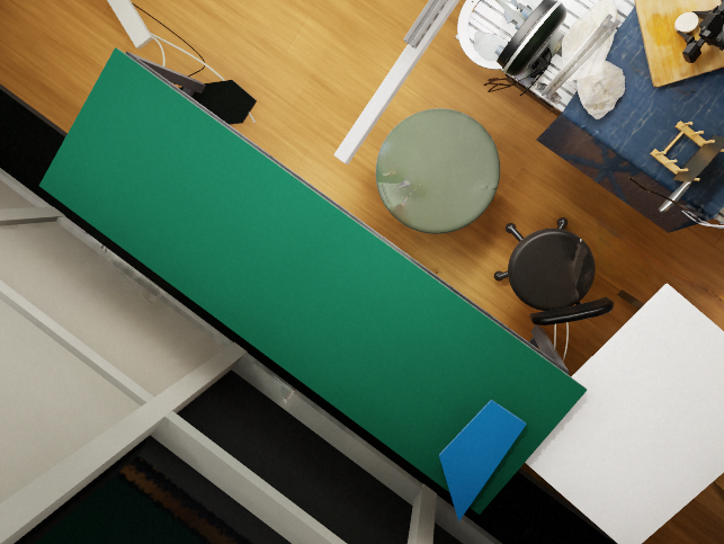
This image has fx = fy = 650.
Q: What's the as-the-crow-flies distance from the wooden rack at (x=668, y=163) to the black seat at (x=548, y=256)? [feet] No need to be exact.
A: roughly 2 ft
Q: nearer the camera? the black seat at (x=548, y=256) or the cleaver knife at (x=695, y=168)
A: the cleaver knife
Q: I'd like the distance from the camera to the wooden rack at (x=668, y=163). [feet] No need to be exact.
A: roughly 7 ft
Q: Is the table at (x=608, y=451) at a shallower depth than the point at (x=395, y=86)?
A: no
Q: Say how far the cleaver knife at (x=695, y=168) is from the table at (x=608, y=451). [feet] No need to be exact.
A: roughly 3 ft
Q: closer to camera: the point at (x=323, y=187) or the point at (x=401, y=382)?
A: the point at (x=401, y=382)
